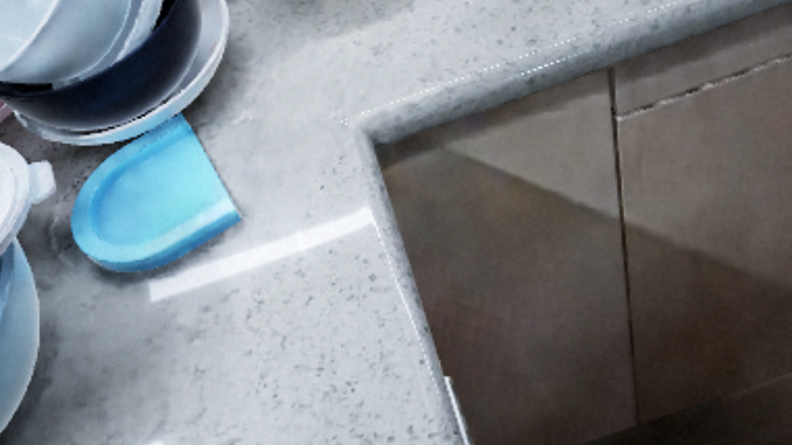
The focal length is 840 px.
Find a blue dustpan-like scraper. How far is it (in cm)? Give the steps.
Pixel: (171, 171)
Opposite edges: (78, 245), (212, 166)
Apparent span = √((212 - 78)² + (245 - 166)²) = 156 px
Real span ≈ 10.3 cm
Depth = focal length · real span / apparent span = 840 · 10.3 / 156 = 55.5 cm
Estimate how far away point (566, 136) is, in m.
0.678
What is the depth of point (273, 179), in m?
0.568
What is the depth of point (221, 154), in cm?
59.4
